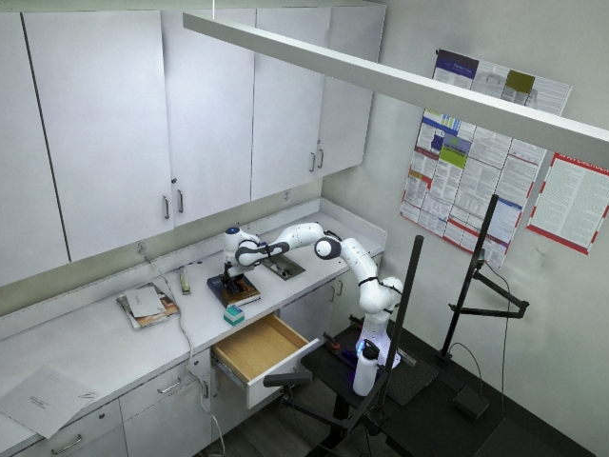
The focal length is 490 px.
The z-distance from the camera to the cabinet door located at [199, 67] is 1.96 m.
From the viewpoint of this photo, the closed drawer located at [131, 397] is 2.09 m away.
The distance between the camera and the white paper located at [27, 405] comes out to 1.92 m.
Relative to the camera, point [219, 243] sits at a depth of 2.91 m.
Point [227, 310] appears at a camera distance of 2.40 m.
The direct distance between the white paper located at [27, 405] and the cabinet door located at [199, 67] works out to 1.48 m.
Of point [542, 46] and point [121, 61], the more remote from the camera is point [542, 46].
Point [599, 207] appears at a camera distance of 2.14 m.
